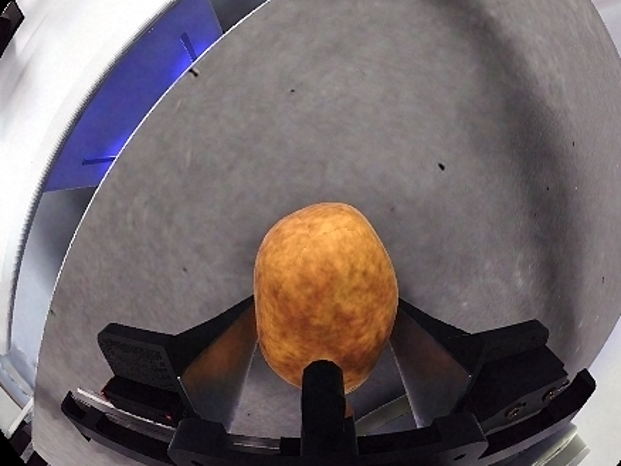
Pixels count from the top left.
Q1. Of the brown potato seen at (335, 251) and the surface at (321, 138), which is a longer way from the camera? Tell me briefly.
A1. Looks like the surface at (321, 138).

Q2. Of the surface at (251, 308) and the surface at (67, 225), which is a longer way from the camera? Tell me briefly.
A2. Looks like the surface at (67, 225).

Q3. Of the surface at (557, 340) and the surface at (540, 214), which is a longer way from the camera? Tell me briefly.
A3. Looks like the surface at (557, 340).

